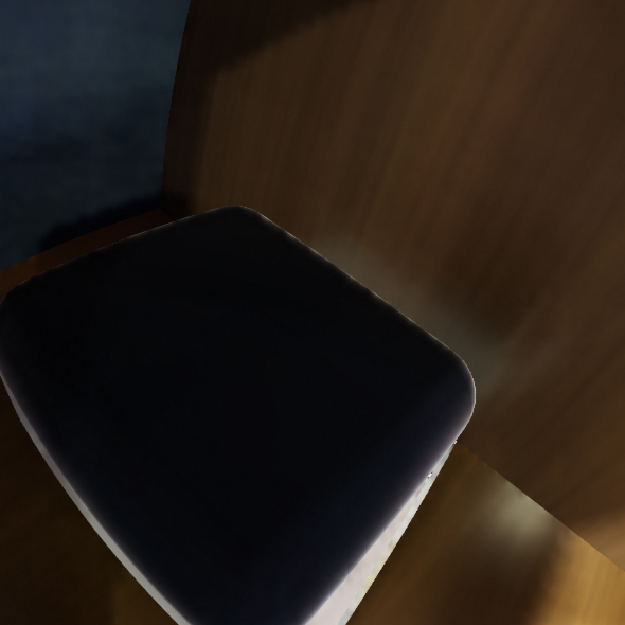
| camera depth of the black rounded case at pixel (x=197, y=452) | 0.068 m |
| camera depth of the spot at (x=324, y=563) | 0.061 m |
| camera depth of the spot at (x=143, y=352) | 0.081 m |
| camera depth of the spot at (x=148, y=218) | 0.237 m |
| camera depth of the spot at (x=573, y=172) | 0.104 m |
